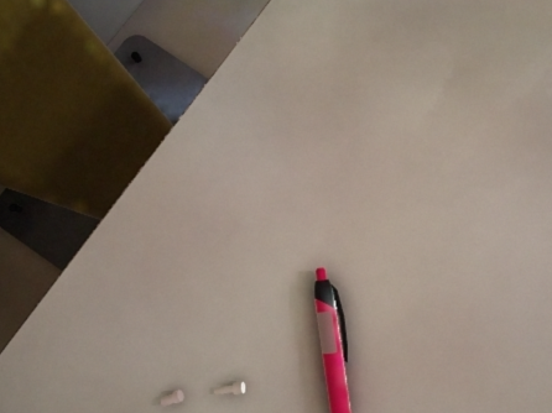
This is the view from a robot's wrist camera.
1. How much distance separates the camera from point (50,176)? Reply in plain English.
Maybe 36 cm.
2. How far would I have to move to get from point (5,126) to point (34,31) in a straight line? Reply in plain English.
Straight line: 8 cm.
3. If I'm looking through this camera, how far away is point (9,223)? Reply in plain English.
I'd say 67 cm.
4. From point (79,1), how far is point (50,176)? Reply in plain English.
Looks like 30 cm.
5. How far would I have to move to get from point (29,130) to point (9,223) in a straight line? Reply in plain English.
About 45 cm.
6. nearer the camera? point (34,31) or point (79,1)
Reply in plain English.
Point (34,31) is nearer the lens.
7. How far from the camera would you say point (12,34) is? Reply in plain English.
Approximately 28 cm.
